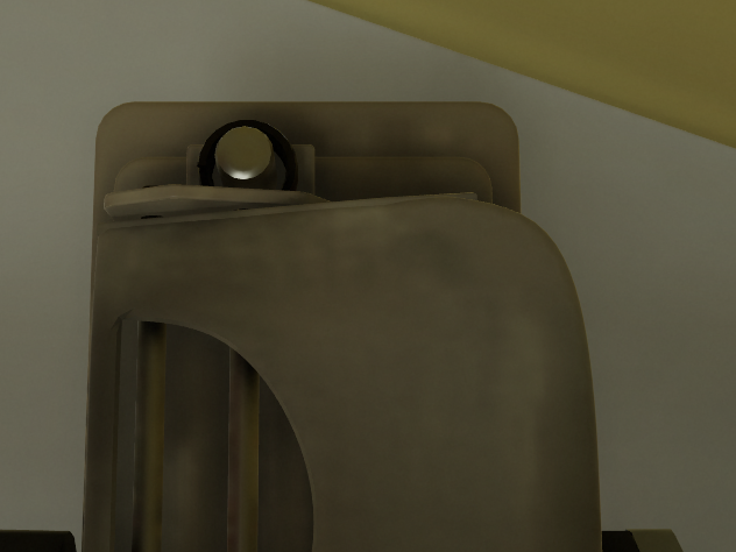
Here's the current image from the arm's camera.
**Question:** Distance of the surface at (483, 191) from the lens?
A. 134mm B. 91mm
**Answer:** A

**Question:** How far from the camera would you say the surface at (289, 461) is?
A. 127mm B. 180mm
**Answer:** A

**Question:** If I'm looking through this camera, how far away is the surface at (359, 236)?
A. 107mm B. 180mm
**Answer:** A

